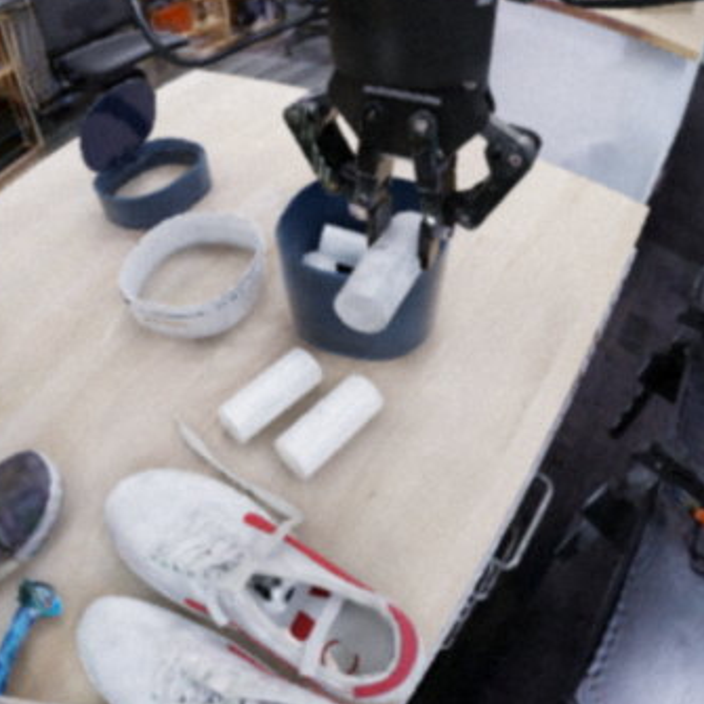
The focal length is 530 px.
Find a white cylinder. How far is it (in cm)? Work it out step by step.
Pixel: (368, 282)
Edges: (363, 256), (409, 286)
Span in pixels = √((409 − 363)² + (286 − 256)²) = 55 px
Physical span ≈ 3.1 cm
Depth = focal length × physical span ÷ span in pixels = 530 × 3.1 ÷ 55 = 29.9 cm
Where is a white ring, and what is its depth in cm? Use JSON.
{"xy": [204, 228], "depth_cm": 48.8}
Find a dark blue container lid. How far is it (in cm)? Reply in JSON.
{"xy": [129, 114], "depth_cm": 48.5}
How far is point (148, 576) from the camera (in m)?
0.298
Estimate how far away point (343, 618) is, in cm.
31.0
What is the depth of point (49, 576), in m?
0.321
